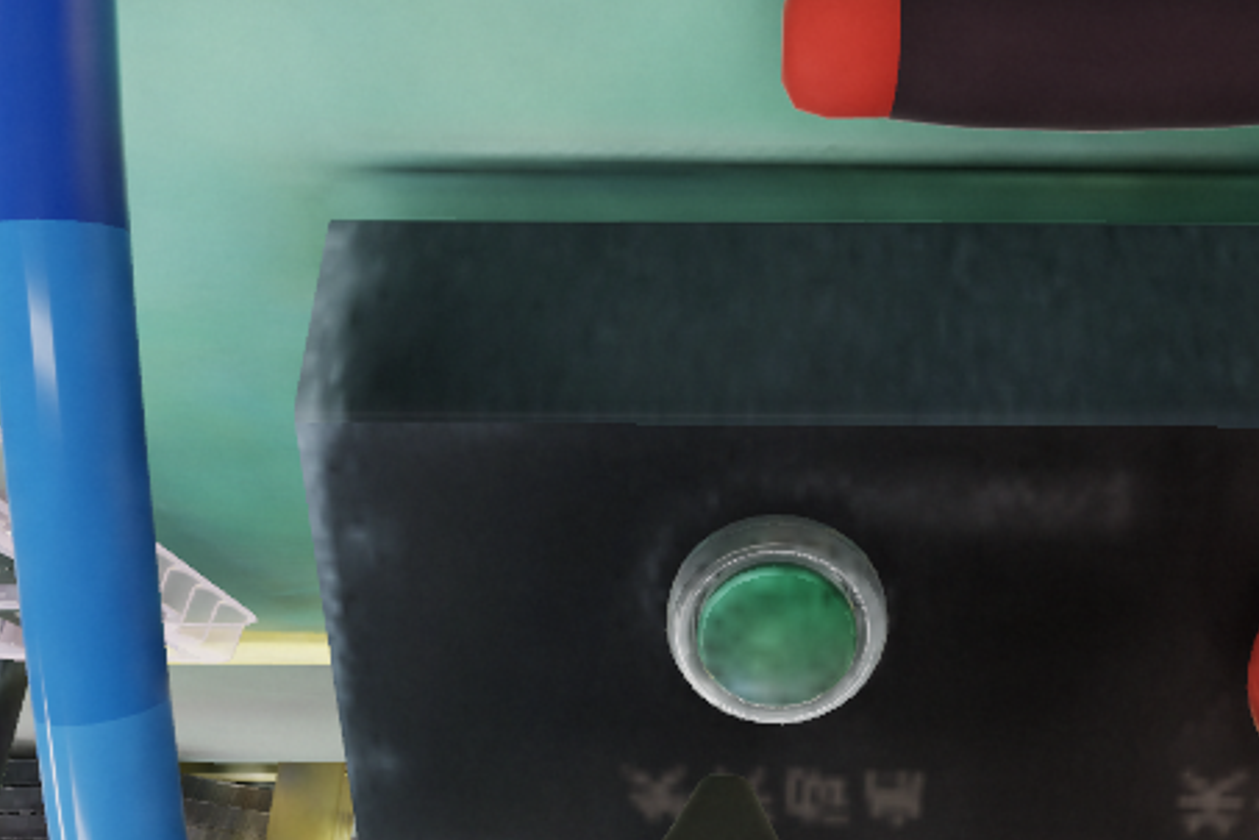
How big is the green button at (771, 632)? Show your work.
Physical size ≈ 2.0 cm
Endpoints: (698, 632), (858, 632)
Size in pixels = 858 − 698 = 160 px
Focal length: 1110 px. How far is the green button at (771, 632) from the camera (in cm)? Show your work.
Distance = focal length × physical size ÷ size in pixels = 1110 × 2.0 ÷ 160 = 13.9 cm
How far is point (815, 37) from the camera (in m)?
0.11
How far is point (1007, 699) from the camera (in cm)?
15.0
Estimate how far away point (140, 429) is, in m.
0.09
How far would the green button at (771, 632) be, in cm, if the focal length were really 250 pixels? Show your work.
Distance = focal length × physical size ÷ size in pixels = 250 × 2.0 ÷ 160 = 3.1 cm
